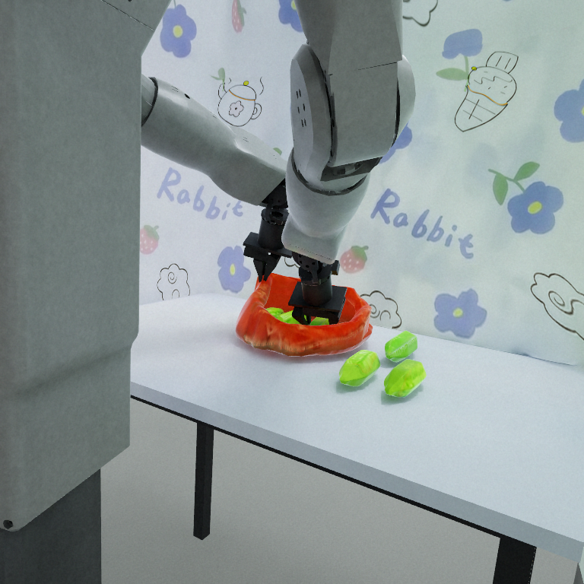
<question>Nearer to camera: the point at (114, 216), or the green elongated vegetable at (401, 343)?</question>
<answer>point at (114, 216)</answer>
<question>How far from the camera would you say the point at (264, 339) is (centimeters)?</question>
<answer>92.6</answer>
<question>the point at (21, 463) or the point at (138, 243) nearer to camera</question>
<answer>point at (21, 463)</answer>
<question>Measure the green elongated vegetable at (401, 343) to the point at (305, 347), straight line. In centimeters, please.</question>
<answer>18.2</answer>
